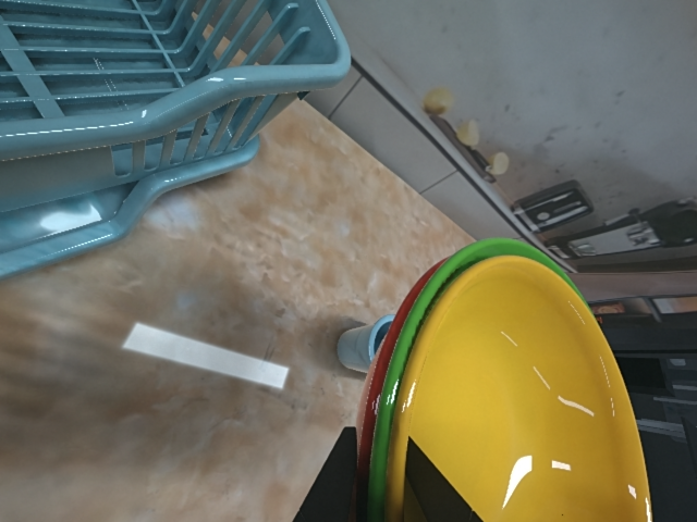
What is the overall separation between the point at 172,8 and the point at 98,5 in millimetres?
63

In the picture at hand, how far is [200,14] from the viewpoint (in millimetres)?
261

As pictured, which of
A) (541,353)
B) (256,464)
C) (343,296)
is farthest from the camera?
(343,296)

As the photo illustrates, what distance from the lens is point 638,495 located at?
0.392 feet

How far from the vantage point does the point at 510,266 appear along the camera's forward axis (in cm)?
10.7

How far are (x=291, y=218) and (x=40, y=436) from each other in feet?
0.99

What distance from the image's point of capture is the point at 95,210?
244mm

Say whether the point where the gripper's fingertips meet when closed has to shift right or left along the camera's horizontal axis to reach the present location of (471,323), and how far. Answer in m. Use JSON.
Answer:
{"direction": "right", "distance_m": 0.054}

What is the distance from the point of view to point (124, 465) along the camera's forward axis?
23.2 centimetres

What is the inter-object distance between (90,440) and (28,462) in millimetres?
34

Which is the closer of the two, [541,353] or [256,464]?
[541,353]

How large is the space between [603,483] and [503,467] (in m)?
0.04

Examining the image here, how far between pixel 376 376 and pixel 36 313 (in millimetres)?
297

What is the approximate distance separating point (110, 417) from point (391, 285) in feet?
1.23

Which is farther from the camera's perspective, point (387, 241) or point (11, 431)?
point (387, 241)

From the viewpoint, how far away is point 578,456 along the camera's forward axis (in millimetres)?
134

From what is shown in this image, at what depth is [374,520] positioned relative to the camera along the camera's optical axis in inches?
2.39

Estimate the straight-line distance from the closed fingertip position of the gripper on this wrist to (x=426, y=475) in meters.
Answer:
0.03

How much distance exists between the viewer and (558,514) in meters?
0.12

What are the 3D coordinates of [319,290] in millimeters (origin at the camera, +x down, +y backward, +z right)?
(42, -383, -40)

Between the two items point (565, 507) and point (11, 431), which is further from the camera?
point (11, 431)

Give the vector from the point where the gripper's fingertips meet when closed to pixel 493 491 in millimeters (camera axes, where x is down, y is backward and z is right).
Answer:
(46, -34, 60)

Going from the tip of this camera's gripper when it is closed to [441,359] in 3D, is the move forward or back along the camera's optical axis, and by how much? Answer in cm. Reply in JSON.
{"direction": "forward", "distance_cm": 3.6}

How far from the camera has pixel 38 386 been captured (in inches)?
8.44

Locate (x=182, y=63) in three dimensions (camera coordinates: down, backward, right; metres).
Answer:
(-0.213, -0.296, -0.179)

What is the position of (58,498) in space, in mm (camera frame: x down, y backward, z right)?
(180, -208, -219)

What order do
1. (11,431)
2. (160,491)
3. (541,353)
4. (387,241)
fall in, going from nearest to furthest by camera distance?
(541,353) → (11,431) → (160,491) → (387,241)
